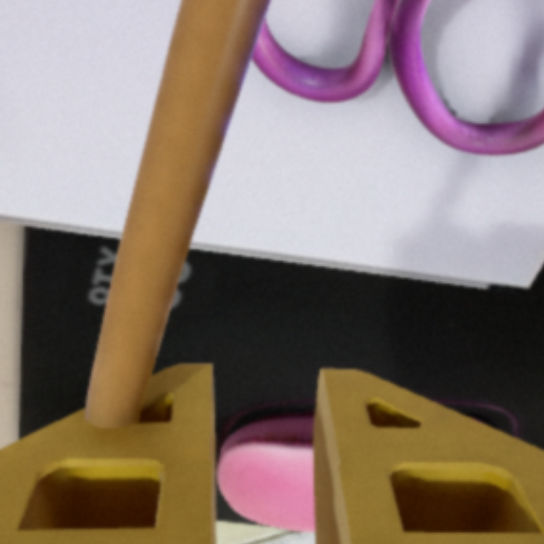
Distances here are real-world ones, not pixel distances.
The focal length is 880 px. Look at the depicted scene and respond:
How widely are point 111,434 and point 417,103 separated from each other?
0.505 feet

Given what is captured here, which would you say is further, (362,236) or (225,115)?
(362,236)

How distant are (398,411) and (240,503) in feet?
0.881

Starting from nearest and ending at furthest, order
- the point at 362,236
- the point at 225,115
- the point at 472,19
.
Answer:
the point at 225,115 < the point at 472,19 < the point at 362,236

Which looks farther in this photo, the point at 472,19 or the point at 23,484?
the point at 472,19

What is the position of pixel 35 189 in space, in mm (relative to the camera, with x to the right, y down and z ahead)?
(-67, -23, 250)

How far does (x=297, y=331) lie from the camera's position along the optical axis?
0.300m

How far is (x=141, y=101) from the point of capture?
0.230 meters

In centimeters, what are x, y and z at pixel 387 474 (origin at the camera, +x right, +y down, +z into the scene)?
(1.0, 1.7, 7.4)

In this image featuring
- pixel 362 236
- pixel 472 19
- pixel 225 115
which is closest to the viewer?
pixel 225 115

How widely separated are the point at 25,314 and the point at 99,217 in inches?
2.21

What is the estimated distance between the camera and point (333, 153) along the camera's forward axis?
0.796 feet

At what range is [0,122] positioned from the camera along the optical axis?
0.234 meters

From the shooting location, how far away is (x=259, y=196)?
0.253 metres

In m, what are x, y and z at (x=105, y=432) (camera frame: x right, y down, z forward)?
(-0.015, 0.015, 0.079)

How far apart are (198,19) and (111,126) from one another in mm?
189

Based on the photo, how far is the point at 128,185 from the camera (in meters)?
0.250

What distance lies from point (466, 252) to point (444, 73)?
63mm

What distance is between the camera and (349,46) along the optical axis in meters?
0.220

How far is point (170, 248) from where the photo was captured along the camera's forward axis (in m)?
0.064

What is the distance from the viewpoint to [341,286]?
0.933 feet

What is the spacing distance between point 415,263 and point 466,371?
6.3cm

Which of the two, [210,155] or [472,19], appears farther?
[472,19]
